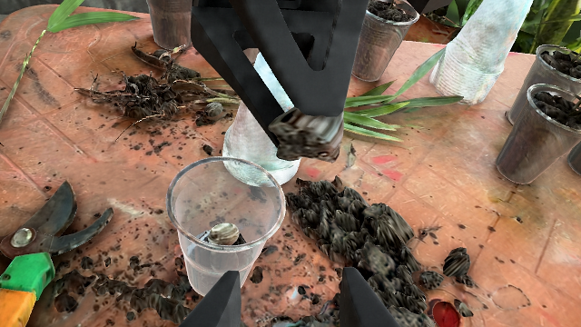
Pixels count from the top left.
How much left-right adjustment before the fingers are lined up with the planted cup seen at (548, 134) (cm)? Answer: Around 23.4 cm right.
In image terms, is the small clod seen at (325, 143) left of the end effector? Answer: no
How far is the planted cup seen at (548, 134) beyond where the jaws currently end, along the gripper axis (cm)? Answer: Roughly 30.2 cm ahead of the tips.
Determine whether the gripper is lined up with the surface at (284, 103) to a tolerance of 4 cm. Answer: no
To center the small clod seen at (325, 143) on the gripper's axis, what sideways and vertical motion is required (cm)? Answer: Move 1.0 cm right and 1.4 cm up.
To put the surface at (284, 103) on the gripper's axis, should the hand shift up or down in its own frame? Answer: You'd move down.
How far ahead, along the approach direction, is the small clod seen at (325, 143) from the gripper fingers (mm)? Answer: Estimated 52 mm.
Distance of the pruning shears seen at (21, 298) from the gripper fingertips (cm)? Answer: It measures 24.5 cm.
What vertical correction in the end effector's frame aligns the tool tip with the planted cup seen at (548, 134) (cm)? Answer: Move the gripper 10.1 cm down.
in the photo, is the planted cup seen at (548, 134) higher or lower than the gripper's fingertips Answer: In the photo, the planted cup seen at (548, 134) appears higher than the gripper's fingertips.
